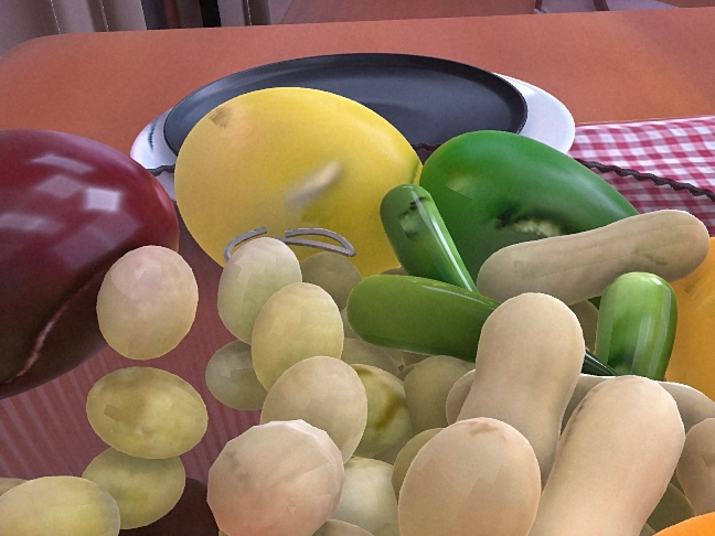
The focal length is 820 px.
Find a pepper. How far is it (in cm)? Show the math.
Position in the image: (412, 314)
Opposite edges: (414, 352), (429, 279)
Span in pixels = sqrt((429 - 414)^2 + (352 - 279)^2) = 75 px
Physical span ≈ 1.4 cm
Distance = focal length * physical span / span in pixels = 820 * 1.4 / 75 = 15.3 cm
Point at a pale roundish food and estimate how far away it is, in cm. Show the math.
Position in the image: (260, 473)
Opposite edges: (231, 439), (319, 527)
Span in pixels = sqrt((319 - 231)^2 + (527 - 439)^2) = 124 px
Physical span ≈ 1.5 cm
Distance = focal length * physical span / span in pixels = 820 * 1.5 / 124 = 9.9 cm
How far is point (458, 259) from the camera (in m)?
0.167
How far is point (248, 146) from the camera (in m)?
0.182
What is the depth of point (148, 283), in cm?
13.3
